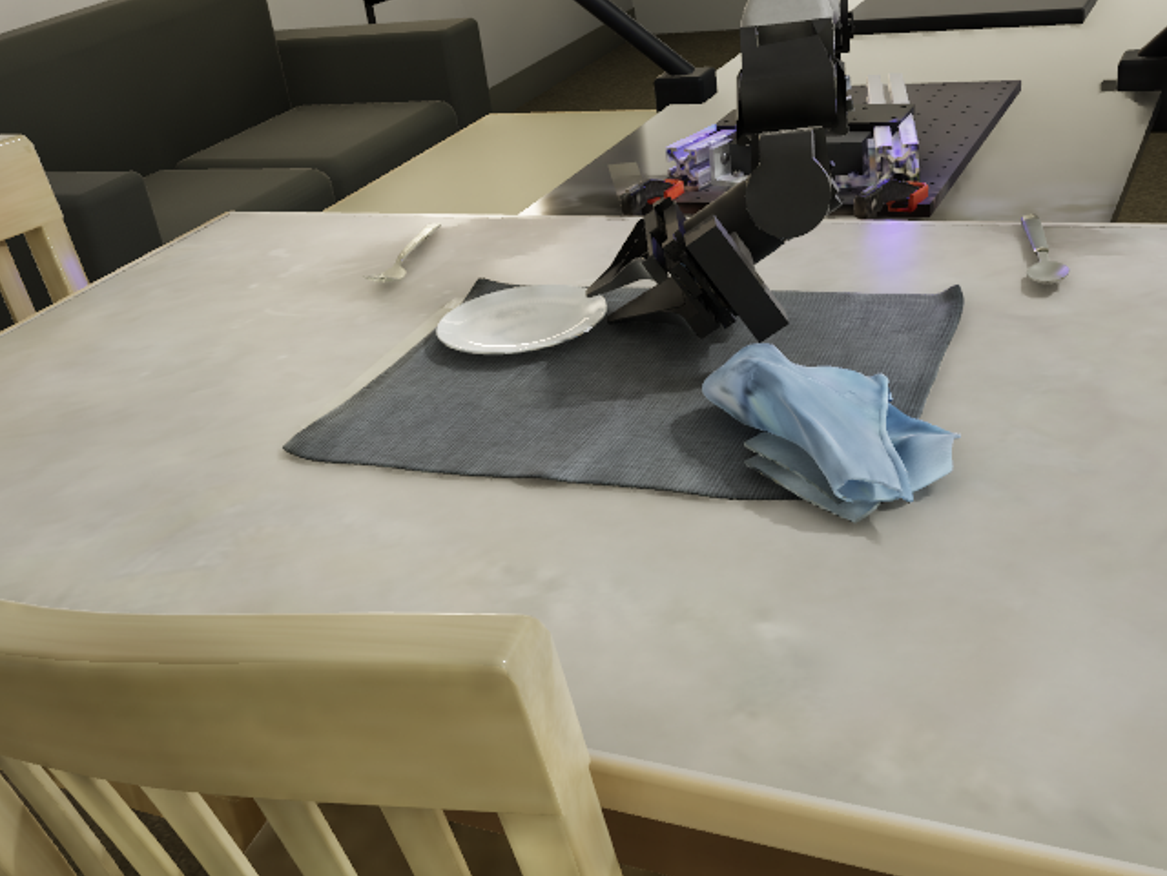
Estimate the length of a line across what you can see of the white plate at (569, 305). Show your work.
Physical size ≈ 13.9 cm
Edges: (437, 336), (605, 302)
Apparent size = sqrt((605 - 437)^2 + (336 - 302)^2) = 171 px
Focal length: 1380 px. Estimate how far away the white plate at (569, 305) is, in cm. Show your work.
Depth = focal length * physical size / apparent size = 1380 * 13.9 / 171 = 112.2 cm
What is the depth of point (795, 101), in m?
0.981
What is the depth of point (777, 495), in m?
0.838
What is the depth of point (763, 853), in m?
0.675
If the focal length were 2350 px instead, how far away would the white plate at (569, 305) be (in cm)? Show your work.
Depth = focal length * physical size / apparent size = 2350 * 13.9 / 171 = 191.0 cm
